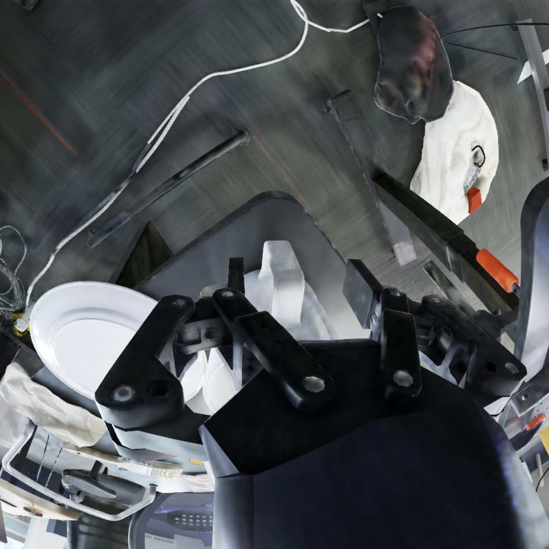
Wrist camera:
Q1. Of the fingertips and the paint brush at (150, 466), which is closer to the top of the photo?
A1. The fingertips

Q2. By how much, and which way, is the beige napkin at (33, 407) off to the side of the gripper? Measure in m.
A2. 0.319m to the left

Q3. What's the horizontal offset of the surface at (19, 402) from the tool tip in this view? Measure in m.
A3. 0.339m to the left

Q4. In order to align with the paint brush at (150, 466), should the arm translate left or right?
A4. Left

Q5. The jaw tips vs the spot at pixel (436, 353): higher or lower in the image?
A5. Higher

